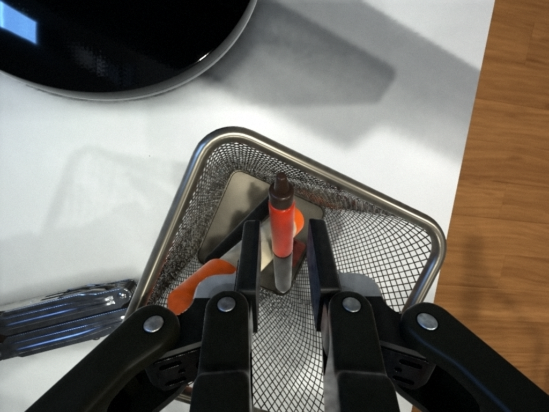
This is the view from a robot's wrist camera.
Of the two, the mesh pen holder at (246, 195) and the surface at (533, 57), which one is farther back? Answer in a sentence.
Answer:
The surface at (533, 57) is the farther one.
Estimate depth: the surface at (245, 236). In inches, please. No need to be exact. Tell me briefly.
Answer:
Maybe 4 inches.
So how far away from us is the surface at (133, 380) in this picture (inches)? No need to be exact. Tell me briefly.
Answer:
Approximately 3 inches.
